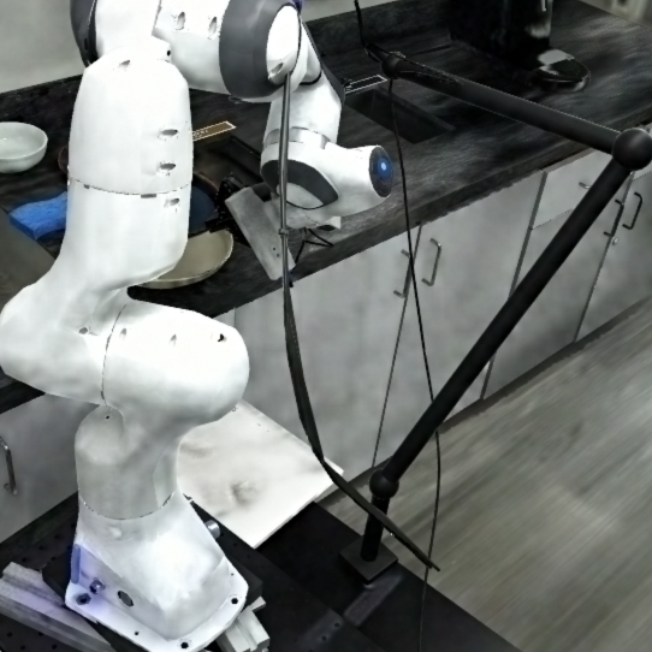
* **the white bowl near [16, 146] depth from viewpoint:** 1.76 metres
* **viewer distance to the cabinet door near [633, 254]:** 2.66 metres
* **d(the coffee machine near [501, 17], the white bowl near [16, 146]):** 1.22 metres
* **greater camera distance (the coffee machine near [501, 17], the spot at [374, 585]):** The coffee machine near [501, 17]
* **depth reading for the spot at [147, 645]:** 1.05 metres
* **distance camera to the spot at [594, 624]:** 2.10 metres
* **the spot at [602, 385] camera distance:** 2.75 metres
